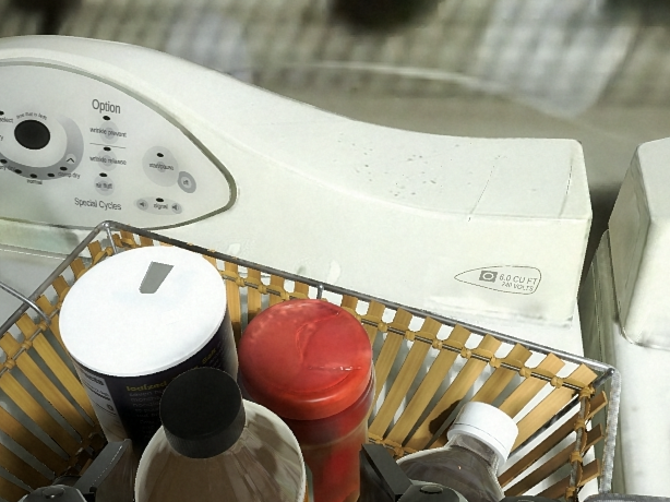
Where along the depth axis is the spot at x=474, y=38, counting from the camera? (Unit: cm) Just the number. 74.6
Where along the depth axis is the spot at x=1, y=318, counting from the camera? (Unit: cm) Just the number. 50.9
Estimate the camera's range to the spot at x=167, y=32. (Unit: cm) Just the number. 78.4
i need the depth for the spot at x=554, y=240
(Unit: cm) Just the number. 48.7
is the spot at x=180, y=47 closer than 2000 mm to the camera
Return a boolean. true
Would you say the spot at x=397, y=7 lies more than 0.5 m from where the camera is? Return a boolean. true
